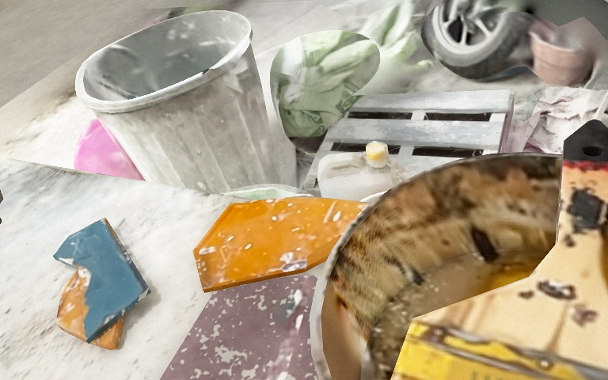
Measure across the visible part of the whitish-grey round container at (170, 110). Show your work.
Physical size: about 42.3 cm
Edge pixels: (102, 124), (263, 93)
Size in pixels = sqrt((263 - 102)^2 + (124 - 93)^2) = 164 px
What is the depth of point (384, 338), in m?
0.279
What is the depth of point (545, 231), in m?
0.291
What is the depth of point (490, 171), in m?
0.282
